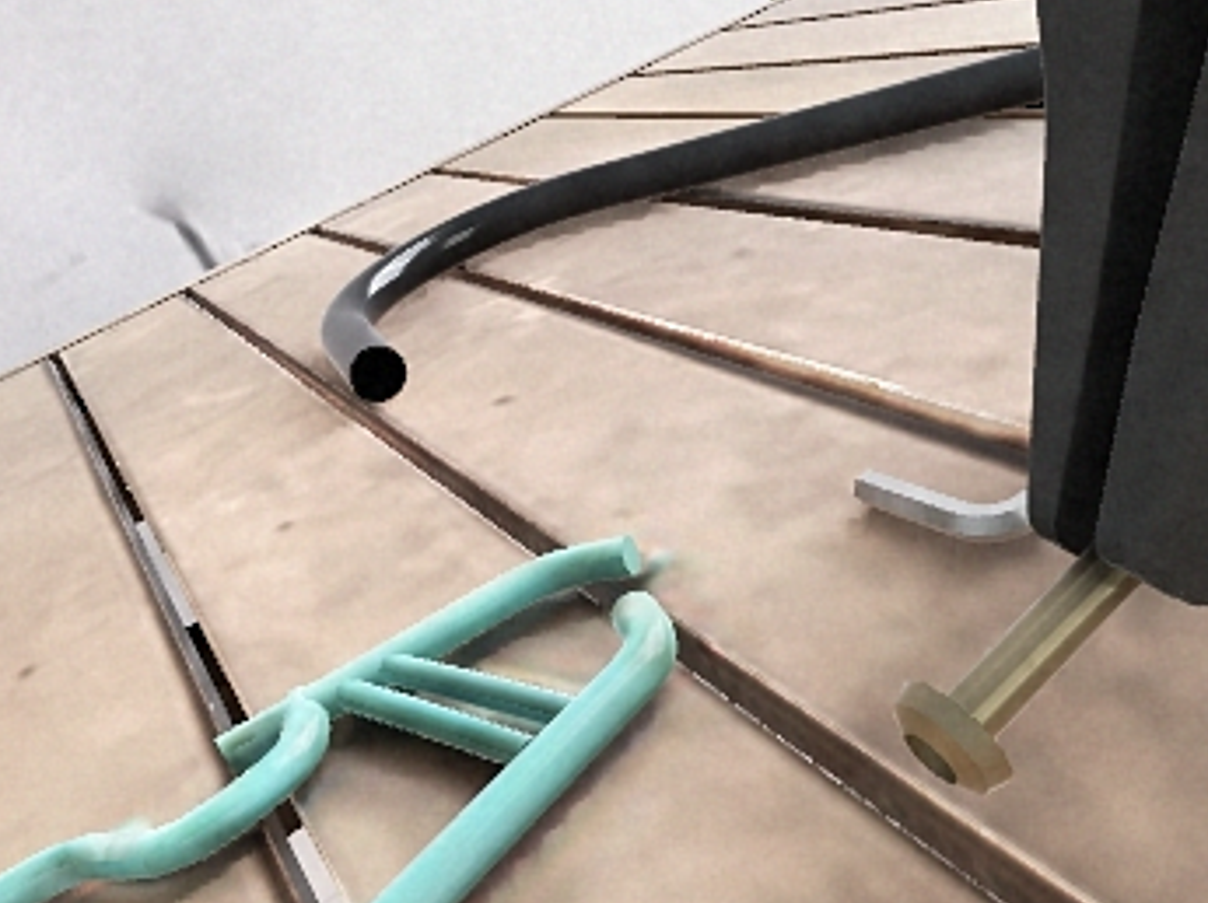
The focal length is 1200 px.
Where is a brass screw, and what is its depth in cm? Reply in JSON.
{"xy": [936, 726], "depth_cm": 8.7}
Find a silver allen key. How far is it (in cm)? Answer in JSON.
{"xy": [989, 516], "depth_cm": 13.4}
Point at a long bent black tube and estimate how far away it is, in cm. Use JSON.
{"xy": [649, 180], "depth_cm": 31.0}
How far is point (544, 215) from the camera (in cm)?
32.5
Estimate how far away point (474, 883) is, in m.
0.116
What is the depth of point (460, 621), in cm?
15.3
